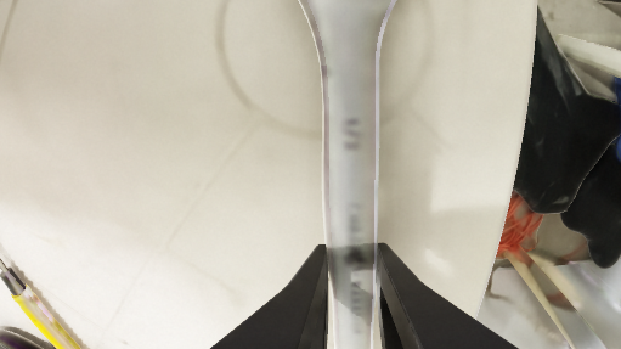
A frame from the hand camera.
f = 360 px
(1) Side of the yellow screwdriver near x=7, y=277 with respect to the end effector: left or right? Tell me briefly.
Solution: The yellow screwdriver near x=7, y=277 lies to the gripper's left.
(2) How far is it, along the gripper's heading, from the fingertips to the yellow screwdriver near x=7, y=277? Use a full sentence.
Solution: Depth-wise, along the approach, the yellow screwdriver near x=7, y=277 lies in front of the fingers by 1.9 centimeters.
